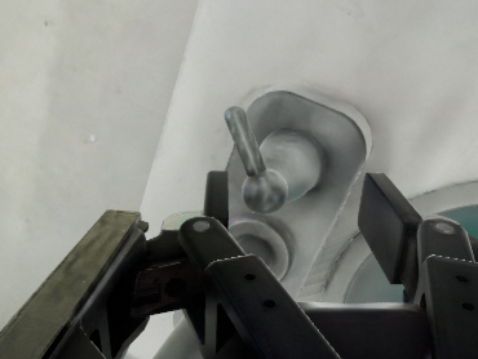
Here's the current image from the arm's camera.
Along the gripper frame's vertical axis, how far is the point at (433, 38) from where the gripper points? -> 4.8 cm up
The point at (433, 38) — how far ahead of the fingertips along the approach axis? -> 4.3 cm
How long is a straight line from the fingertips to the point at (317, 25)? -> 8.1 cm
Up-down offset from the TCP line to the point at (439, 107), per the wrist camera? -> 2.1 cm up
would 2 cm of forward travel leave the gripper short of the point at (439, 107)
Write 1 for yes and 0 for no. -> 1
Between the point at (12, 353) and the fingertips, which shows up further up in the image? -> the fingertips
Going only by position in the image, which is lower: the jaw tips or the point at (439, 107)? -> the jaw tips
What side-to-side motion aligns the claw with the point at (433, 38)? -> 6.0 cm right
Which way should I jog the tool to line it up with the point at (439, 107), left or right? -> right
